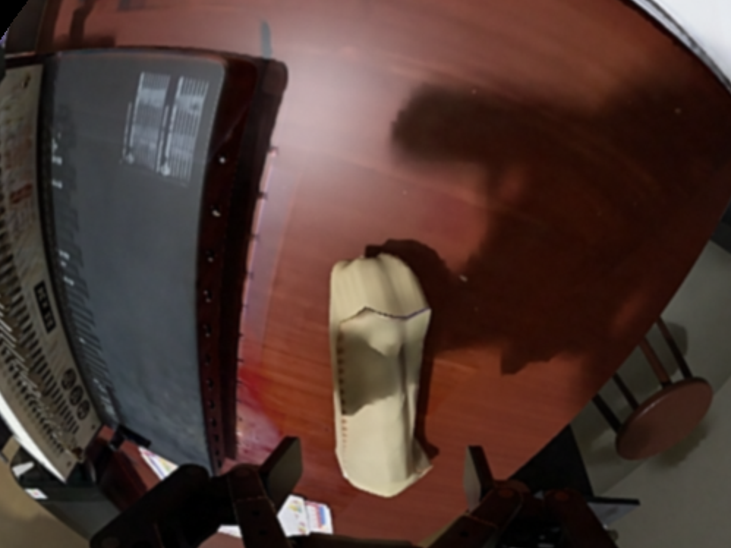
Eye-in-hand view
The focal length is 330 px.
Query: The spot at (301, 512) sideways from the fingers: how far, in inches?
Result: 5.2in left
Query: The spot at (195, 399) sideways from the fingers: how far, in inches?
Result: 5.4in left
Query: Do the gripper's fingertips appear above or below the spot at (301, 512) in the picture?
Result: above
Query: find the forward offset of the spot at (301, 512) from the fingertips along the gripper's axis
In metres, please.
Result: ~0.194m
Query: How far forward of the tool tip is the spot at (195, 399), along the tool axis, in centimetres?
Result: ~4.0cm
